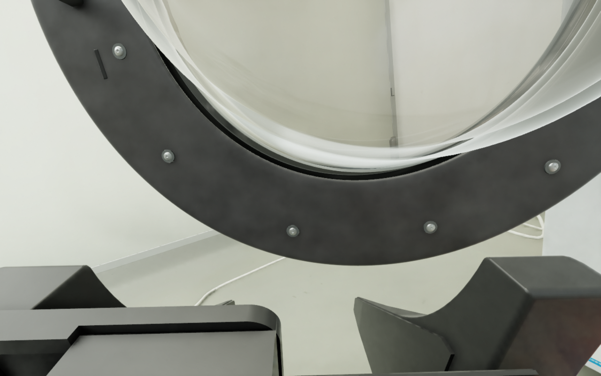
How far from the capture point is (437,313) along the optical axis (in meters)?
0.068

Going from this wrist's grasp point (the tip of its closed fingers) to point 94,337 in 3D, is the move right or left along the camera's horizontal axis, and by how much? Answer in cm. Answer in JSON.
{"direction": "left", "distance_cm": 2.7}

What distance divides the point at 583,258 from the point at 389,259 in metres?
0.252

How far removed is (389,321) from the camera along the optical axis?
0.098 m

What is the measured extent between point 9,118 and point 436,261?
3.470 ft

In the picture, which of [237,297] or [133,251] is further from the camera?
[133,251]

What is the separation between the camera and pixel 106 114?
0.591ft

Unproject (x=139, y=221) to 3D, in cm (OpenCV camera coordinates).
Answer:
(-46.9, 9.8, 70.5)

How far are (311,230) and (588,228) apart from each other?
0.999 ft

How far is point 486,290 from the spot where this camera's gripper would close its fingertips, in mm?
119

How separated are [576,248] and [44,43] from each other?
1036mm

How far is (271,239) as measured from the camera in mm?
199

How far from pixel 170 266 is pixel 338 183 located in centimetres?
79.3

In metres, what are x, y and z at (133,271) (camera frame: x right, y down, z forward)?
(-0.549, 0.273, 0.795)

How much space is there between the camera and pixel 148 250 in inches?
28.52

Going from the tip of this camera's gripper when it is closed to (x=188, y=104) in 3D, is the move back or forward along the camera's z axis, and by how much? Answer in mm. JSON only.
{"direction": "forward", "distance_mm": 24}

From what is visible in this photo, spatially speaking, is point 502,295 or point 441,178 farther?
point 441,178

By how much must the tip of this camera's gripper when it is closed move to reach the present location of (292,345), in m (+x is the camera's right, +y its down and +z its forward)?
(-0.010, 0.204, 0.275)

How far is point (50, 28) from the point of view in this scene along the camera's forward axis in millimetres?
167

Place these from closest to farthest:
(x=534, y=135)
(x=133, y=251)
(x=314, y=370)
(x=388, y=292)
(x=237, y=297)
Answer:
(x=534, y=135) → (x=314, y=370) → (x=388, y=292) → (x=237, y=297) → (x=133, y=251)

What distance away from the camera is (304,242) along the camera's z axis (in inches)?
7.78

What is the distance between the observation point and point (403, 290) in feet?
1.678

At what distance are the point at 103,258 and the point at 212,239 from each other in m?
0.339

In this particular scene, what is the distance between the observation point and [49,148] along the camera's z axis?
0.597 m

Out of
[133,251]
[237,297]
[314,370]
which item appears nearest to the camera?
[314,370]

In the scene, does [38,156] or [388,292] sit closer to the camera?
[388,292]

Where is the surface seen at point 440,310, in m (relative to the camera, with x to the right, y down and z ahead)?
(0.039, 0.034, 0.067)
